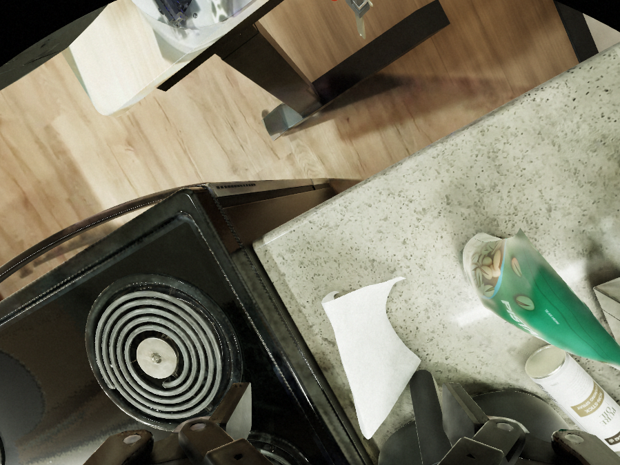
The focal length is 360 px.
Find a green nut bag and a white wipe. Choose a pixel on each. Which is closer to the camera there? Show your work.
Green nut bag: at (552, 304), depth ~ 29.0 cm
White wipe: at (360, 337), depth ~ 40.2 cm
Depths: 29.0 < 40.2
Answer: green nut bag
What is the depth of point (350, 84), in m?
1.115
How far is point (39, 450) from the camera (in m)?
0.569
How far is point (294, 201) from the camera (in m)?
0.792
